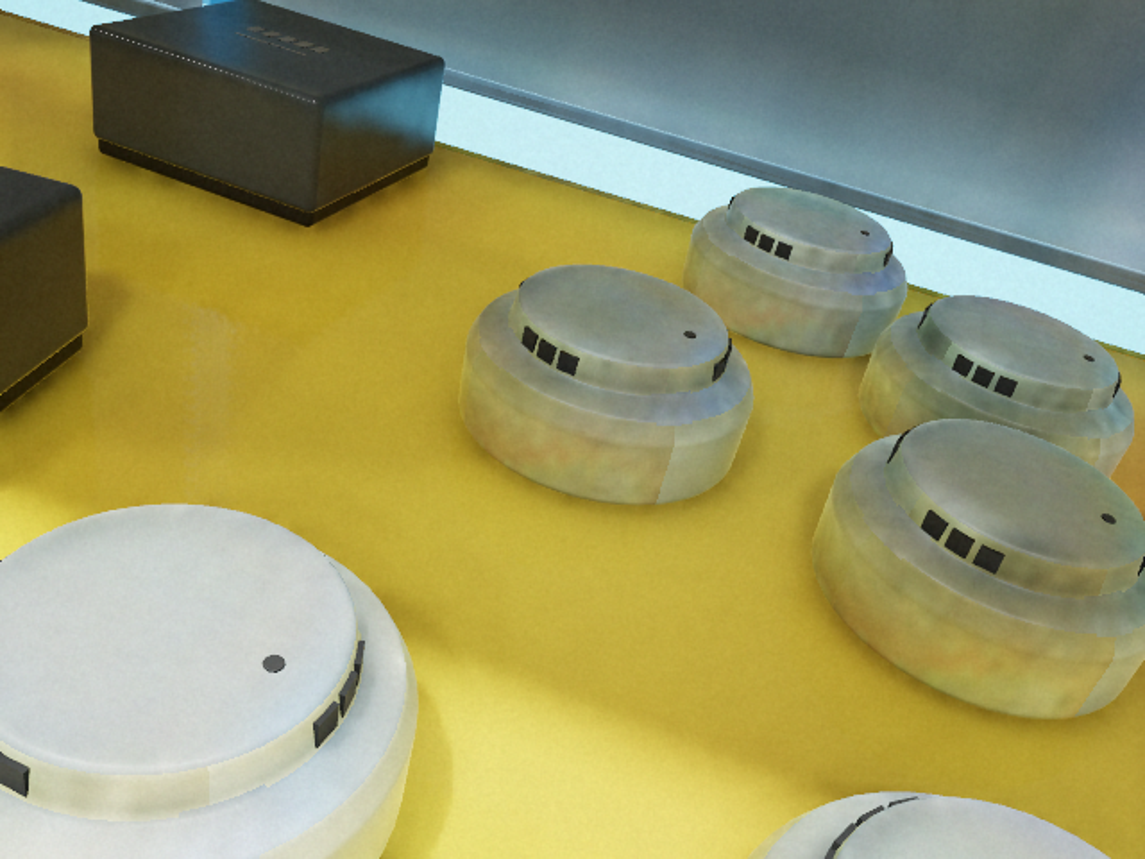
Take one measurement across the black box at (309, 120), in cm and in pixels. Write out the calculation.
True span: about 15.3 cm
Edge pixels: (89, 53), (429, 158)
Span in pixels = sqrt((429 - 89)^2 + (158 - 53)^2) = 356 px
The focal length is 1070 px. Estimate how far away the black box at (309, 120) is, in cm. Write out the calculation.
Distance = focal length * true span / span in pixels = 1070 * 15.3 / 356 = 46.0 cm
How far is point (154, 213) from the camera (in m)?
0.435
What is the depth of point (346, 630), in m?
0.202
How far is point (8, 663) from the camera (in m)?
0.180
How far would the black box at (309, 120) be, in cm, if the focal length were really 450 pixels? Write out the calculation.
Distance = focal length * true span / span in pixels = 450 * 15.3 / 356 = 19.3 cm
